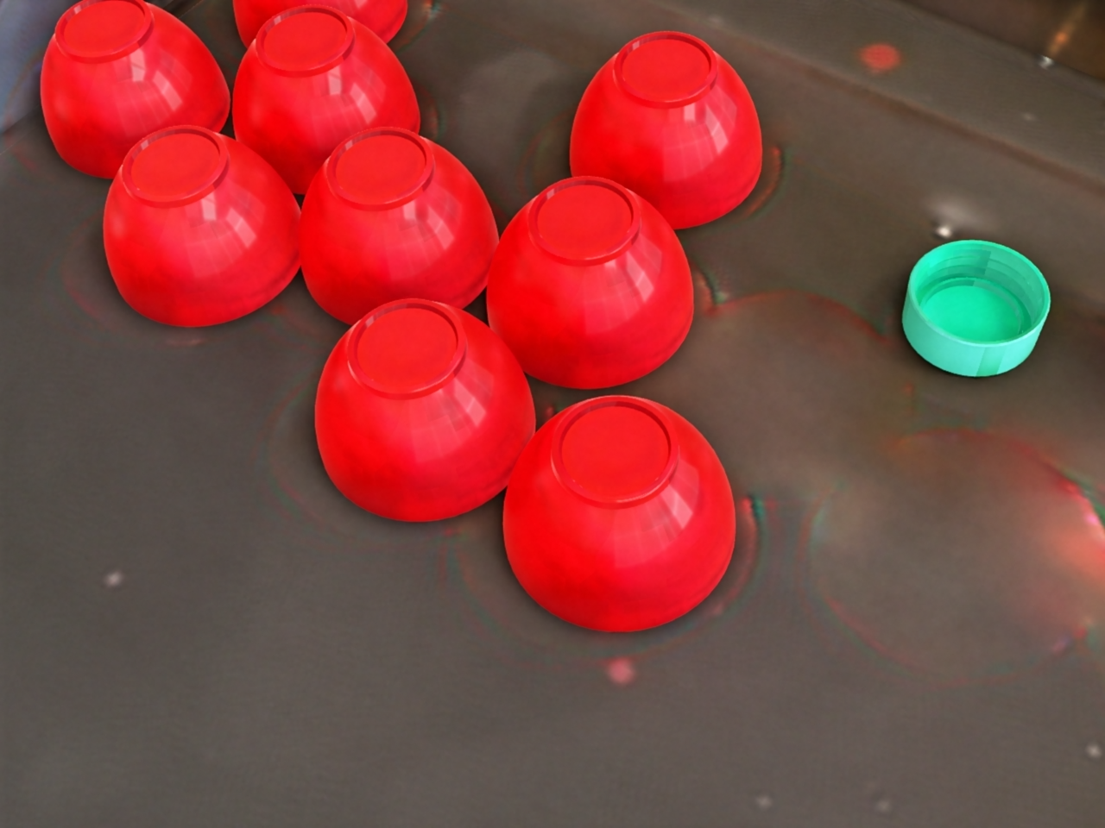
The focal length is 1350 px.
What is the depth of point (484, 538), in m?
0.243
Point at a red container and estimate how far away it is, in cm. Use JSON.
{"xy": [663, 530], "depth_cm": 21.8}
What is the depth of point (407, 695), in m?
0.227
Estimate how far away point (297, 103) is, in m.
0.281
